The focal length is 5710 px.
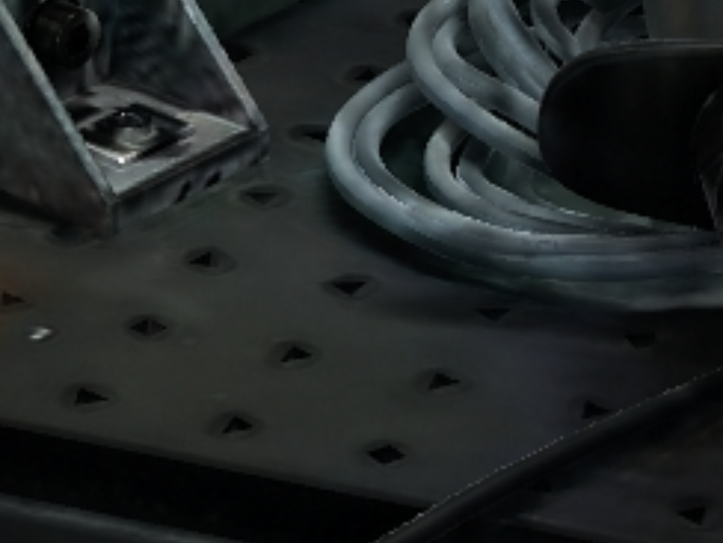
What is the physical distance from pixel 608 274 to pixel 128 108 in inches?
3.85

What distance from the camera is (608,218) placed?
96.0cm

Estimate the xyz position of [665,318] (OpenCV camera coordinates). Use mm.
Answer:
(49, 8, 928)

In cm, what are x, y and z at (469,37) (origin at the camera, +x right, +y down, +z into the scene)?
(1.9, -4.1, 100.8)

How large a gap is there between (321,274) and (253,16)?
0.093 metres

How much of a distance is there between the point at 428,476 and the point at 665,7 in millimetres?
103

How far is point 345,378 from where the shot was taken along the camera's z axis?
91.0 cm

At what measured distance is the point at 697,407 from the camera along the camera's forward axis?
902 mm

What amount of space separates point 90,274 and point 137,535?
6.6 cm

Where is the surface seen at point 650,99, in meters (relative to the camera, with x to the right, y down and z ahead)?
(0.046, -0.027, 0.905)

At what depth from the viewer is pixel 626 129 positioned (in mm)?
908

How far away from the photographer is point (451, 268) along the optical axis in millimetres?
944

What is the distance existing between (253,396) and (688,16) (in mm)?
96

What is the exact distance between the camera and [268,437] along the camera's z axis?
2.928 feet

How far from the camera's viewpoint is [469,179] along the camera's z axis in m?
0.959

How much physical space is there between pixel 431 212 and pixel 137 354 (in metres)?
0.058

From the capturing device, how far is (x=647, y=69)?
903mm

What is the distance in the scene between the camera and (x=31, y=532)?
89.0cm
